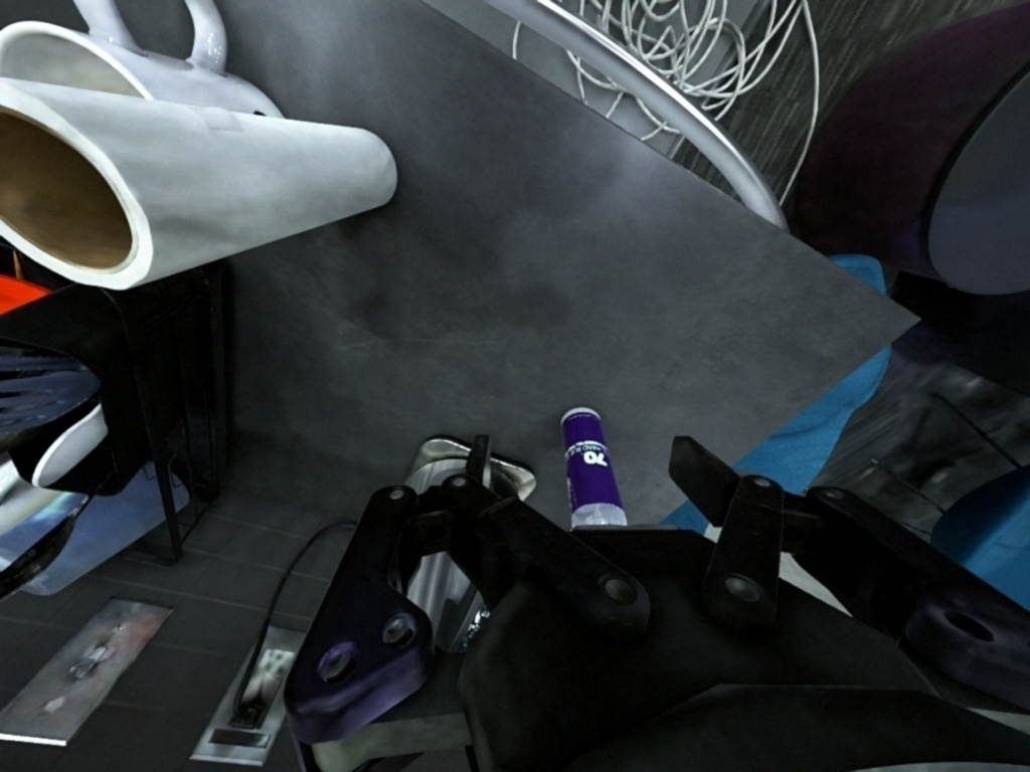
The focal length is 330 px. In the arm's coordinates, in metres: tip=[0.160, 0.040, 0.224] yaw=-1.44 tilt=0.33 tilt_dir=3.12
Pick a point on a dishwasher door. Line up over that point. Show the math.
Dishwasher door: at (624, 73)
Going straight down, the gripper lands at: (553, 303)
Gap right in the picture ≈ 0.050 m
Gap up in the picture ≈ 0.174 m
Picture right, in the arm's axes = (cos(yaw), sin(yaw)) = (cos(-1.44), sin(-1.44)) = (0.130, -0.991)
Picture up, in the arm's axes = (-sin(yaw), cos(yaw)) = (0.991, 0.130)
Move = gap right × picture right + gap up × picture up = 0.050 × (0.130, -0.991) + 0.174 × (0.991, 0.130) = (0.179, -0.027) m
Target = tip + move = (0.160, 0.040) + (0.179, -0.027) = (0.339, 0.013) m
Length of the move = √(0.179² + (-0.027)²) = 0.181 m
Lined up before the move (within 0.02 m)? 0.181 ≥ 0.02, so no
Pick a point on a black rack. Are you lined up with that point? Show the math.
Black rack: at (213, 353)
Going straight down, the gripper lands at: (553, 303)
Gap right in the picture ≈ -0.320 m
Gap up in the picture ≈ -0.042 m
Picture right, in the arm's axes = (cos(yaw), sin(yaw)) = (cos(-1.44), sin(-1.44)) = (0.130, -0.991)
Picture up, in the arm's axes = (-sin(yaw), cos(yaw)) = (0.991, 0.130)
Move = gap right × picture right + gap up × picture up = -0.320 × (0.130, -0.991) + (-0.042) × (0.991, 0.130) = (-0.083, 0.312) m
Target = tip + move = (0.160, 0.040) + (-0.083, 0.312) = (0.077, 0.352) m
Length of the move = √((-0.083)² + 0.312²) = 0.323 m
Lined up (within 0.02 m)? 0.323 ≥ 0.02, so no
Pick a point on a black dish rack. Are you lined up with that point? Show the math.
Black dish rack: at (160, 462)
Going straight down, the gripper lands at: (553, 303)
Gap right in the picture ≈ -0.342 m
Gap up in the picture ≈ -0.109 m
Picture right, in the arm's axes = (cos(yaw), sin(yaw)) = (cos(-1.44), sin(-1.44)) = (0.130, -0.991)
Picture up, in the arm's axes = (-sin(yaw), cos(yaw)) = (0.991, 0.130)
Move = gap right × picture right + gap up × picture up = -0.342 × (0.130, -0.991) + (-0.109) × (0.991, 0.130) = (-0.152, 0.325) m
Target = tip + move = (0.160, 0.040) + (-0.152, 0.325) = (0.008, 0.365) m
Length of the move = √((-0.152)² + 0.325²) = 0.359 m
Lined up (within 0.02 m)? 0.359 ≥ 0.02, so no
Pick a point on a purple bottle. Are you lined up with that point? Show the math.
Purple bottle: at (591, 481)
Going straight down, the gripper lands at: (553, 303)
Gap right in the picture ≈ 0.039 m
Gap up in the picture ≈ -0.126 m
Picture right, in the arm's axes = (cos(yaw), sin(yaw)) = (cos(-1.44), sin(-1.44)) = (0.130, -0.991)
Picture up, in the arm's axes = (-sin(yaw), cos(yaw)) = (0.991, 0.130)
Move = gap right × picture right + gap up × picture up = 0.039 × (0.130, -0.991) + (-0.126) × (0.991, 0.130) = (-0.120, -0.055) m
Target = tip + move = (0.160, 0.040) + (-0.120, -0.055) = (0.040, -0.015) m
Length of the move = √((-0.120)² + (-0.055)²) = 0.132 m
Lined up (within 0.02 m)? 0.132 ≥ 0.02, so no
